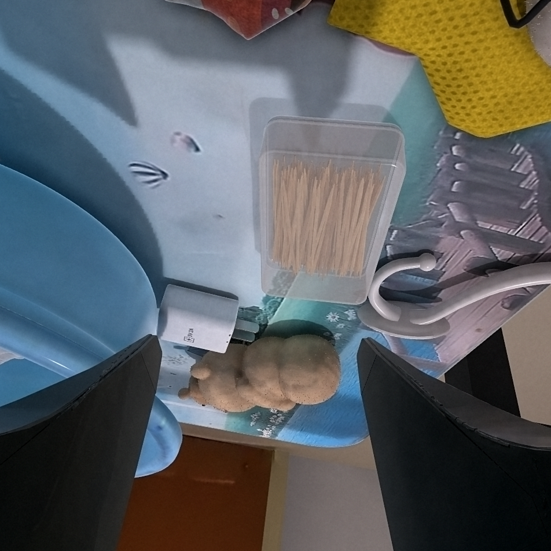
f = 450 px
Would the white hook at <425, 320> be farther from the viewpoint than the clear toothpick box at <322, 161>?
Yes
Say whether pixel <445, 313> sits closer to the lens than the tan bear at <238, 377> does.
Yes
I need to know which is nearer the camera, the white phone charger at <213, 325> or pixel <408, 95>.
Pixel <408, 95> is nearer.
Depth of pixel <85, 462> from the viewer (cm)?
I'd estimate 9.3 cm.
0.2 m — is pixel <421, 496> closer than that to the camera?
Yes
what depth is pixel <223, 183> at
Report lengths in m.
0.208 m, roughly.
